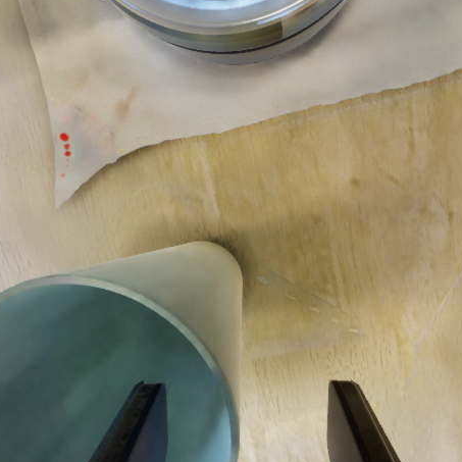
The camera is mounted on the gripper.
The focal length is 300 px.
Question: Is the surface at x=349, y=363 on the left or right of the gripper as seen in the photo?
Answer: Right

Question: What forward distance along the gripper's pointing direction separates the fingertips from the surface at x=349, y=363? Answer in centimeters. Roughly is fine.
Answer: 12 centimeters

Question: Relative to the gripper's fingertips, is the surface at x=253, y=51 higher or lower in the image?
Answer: Higher

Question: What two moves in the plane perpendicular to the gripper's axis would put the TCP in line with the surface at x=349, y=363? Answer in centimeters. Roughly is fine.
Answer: Right by 7 centimeters, down by 6 centimeters

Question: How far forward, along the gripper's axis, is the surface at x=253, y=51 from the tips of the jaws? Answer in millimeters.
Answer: 80 millimeters

